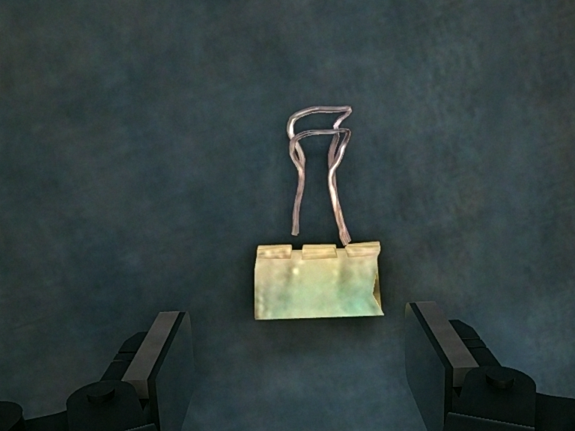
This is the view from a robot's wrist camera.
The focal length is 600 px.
Input: How much left-right adjustment before the fingers are lined up with the yellow binder clip at (293, 286)? (in cm)
Output: 0.1 to the left
Input: How far across, left or right, is the spot at pixel (46, 29) from the jaws? (in cm)
Output: 6.5 to the left
Input: The gripper must shift which way to line up with the spot at pixel (466, 75), left or right?
Output: right
